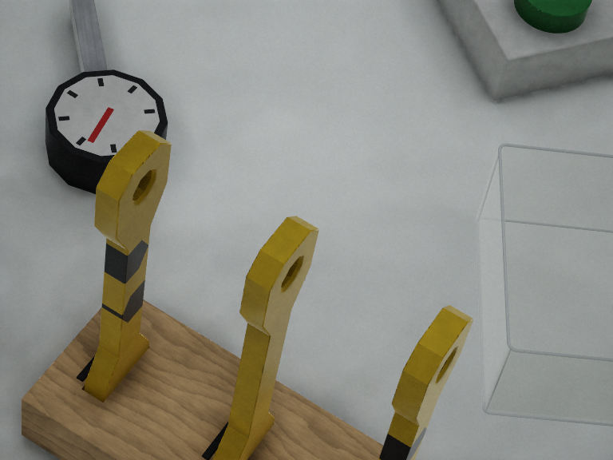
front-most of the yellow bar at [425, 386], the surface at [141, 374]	yellow bar at [425, 386]
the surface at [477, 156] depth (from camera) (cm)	68.6
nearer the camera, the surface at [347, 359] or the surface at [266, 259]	surface at [266, 259]
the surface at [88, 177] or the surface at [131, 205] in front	surface at [131, 205]
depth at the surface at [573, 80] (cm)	71.2
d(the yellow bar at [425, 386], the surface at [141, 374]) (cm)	14.6
